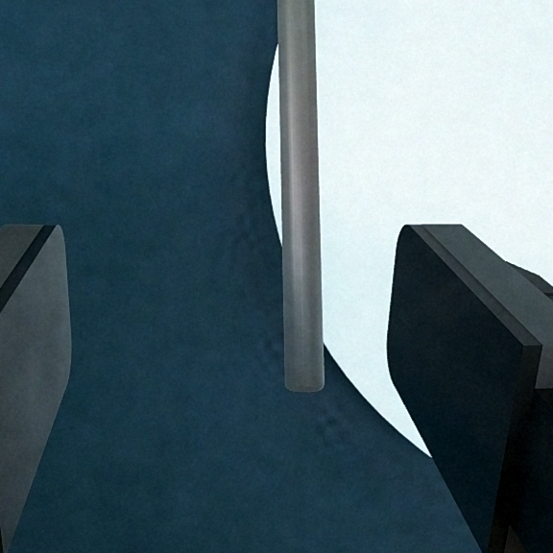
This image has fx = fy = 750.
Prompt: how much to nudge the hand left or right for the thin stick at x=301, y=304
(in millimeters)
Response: 11 mm to the right.

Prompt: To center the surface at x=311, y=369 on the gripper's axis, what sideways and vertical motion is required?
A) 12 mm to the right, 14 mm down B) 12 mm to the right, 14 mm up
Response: A

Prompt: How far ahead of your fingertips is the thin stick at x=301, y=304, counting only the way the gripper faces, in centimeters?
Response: 1.4 cm.

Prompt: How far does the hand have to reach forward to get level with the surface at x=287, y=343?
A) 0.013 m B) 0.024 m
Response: A

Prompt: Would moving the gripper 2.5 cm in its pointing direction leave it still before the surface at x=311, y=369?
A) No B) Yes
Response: A

